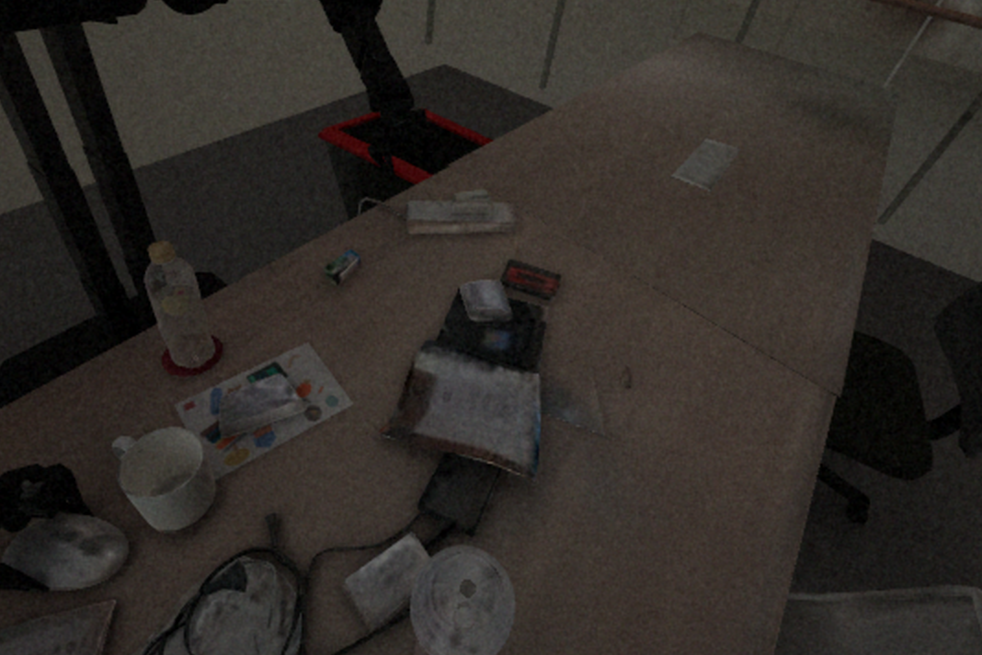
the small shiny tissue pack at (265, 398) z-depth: 0.787 m
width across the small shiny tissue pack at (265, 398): 0.069 m
